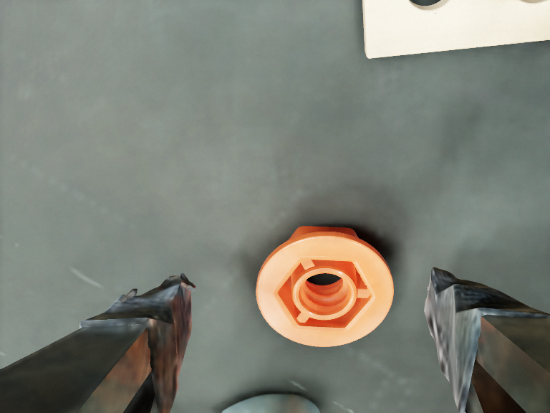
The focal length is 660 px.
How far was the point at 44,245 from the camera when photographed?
0.575 feet

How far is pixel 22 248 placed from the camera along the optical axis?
17.6 cm

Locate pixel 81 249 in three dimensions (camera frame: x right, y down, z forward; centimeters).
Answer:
(-5.2, 1.1, 17.6)

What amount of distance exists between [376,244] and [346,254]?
1.8 cm

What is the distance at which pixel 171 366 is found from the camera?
0.417 ft

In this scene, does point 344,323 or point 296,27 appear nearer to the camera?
point 296,27

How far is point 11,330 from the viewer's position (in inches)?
7.48

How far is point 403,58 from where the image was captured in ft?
0.486

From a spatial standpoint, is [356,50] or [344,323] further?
[344,323]

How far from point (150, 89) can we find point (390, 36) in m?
0.056

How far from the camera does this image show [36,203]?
0.169 meters

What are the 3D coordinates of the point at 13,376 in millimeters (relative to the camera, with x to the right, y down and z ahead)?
(-38, 25, 96)

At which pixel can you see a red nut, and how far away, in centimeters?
(324, 323), 17.0 centimeters

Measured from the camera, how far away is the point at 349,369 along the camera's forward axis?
19.4cm

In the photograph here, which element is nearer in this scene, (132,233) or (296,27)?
(296,27)

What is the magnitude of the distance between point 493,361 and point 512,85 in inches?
2.66

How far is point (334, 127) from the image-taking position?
157mm

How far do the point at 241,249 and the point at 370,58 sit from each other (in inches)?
2.35
